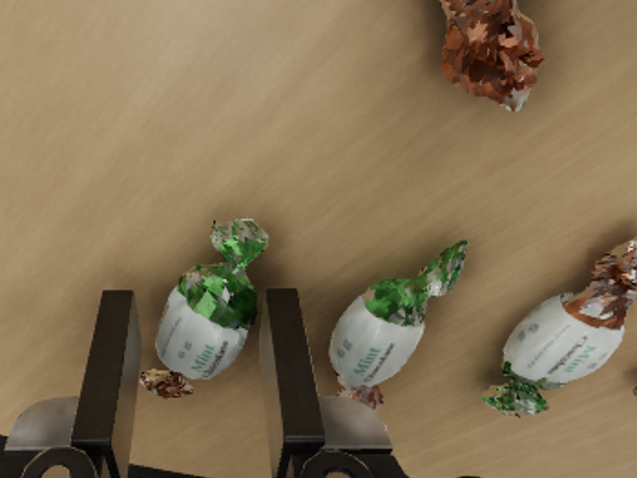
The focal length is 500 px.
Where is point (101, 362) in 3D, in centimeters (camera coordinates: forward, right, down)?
(8.6, -4.2, 2.4)

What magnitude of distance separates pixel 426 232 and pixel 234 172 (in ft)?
0.150

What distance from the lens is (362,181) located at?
0.106m

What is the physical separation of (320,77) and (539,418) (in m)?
0.144

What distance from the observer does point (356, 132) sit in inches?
3.86

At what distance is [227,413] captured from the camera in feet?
0.508

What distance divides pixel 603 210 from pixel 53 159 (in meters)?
0.115

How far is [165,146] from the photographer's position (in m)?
0.091

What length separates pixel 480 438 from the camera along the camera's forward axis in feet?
0.611

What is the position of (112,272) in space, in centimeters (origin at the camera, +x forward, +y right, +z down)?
(10.9, -5.0, 0.8)

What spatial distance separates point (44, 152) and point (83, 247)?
25mm

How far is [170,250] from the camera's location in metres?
0.108

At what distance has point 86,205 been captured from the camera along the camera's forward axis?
96mm

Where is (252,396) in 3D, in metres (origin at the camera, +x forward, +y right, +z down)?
(0.151, -0.023, 0.049)

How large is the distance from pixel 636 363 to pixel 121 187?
0.153 metres

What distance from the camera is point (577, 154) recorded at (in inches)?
4.39

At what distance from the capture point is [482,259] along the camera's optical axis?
0.127 metres
